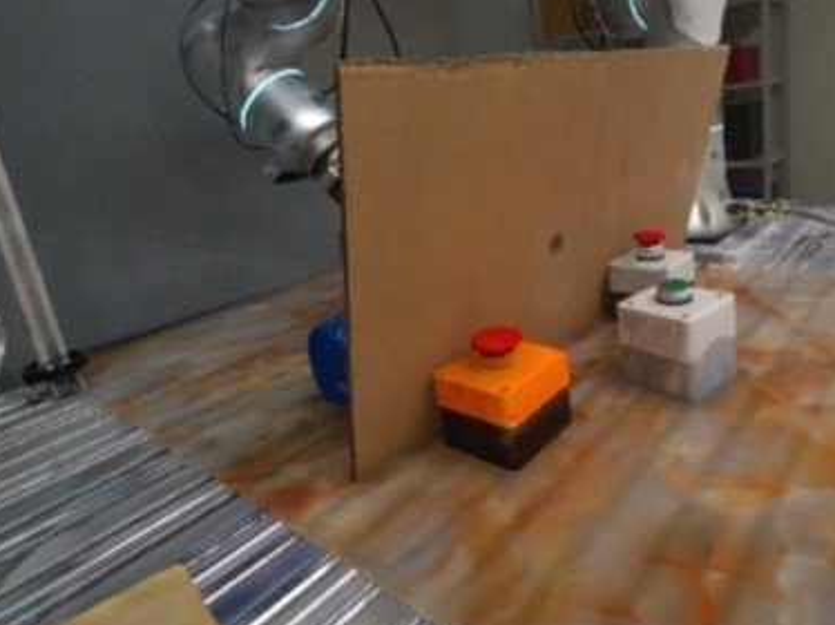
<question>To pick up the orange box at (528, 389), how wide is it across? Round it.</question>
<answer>10 cm</answer>
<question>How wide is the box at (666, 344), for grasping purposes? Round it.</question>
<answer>9 cm</answer>
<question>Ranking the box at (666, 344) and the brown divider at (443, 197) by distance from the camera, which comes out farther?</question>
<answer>the box</answer>
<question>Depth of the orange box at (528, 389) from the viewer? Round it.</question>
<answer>40 cm</answer>
